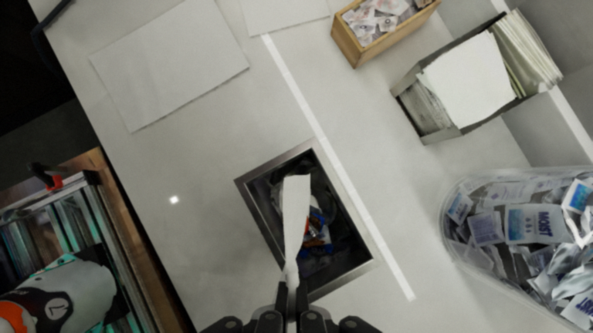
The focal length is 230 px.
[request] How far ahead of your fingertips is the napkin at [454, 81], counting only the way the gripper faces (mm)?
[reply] The napkin at [454, 81] is 196 mm ahead.
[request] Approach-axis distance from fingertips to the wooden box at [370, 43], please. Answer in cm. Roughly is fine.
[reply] Roughly 25 cm.
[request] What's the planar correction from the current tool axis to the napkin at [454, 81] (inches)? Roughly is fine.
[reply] Move 10 in to the right and 9 in up.
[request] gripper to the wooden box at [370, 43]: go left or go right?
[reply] I'm going with right.
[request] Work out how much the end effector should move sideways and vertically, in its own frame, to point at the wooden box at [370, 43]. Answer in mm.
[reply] The in-plane displacement from the gripper axis to the wooden box at [370, 43] amounts to 139 mm to the right and 324 mm up.
